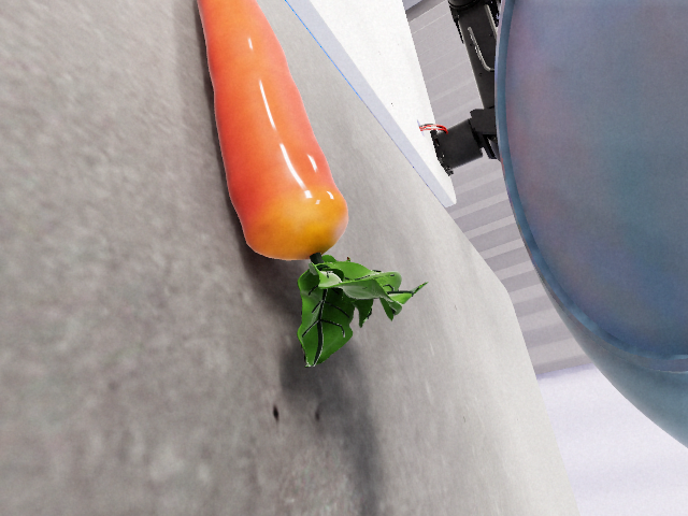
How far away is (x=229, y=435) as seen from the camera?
121mm

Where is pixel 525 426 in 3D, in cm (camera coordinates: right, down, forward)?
(22.0, 20.4, 52.4)

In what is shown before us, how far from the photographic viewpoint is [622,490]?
1.25 meters

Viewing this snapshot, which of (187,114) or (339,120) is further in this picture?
(339,120)

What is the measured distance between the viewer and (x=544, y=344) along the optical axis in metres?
1.47

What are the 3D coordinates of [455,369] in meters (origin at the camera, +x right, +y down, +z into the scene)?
(0.088, 0.088, 0.341)

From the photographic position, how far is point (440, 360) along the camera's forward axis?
1.032ft

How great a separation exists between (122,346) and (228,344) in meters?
0.04

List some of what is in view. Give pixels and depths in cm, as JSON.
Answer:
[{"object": "carrot", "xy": [257, 158], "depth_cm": 14.0}]

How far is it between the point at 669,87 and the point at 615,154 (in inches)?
0.87

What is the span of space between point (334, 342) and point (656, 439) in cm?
150.6

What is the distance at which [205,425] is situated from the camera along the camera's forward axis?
4.53 inches

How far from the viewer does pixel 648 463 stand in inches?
48.38

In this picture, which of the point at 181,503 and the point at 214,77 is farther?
the point at 214,77

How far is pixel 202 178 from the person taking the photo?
0.487 ft

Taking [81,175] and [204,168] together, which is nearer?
[81,175]

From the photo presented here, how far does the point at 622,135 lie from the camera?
0.10 metres

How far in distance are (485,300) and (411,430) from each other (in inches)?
15.17
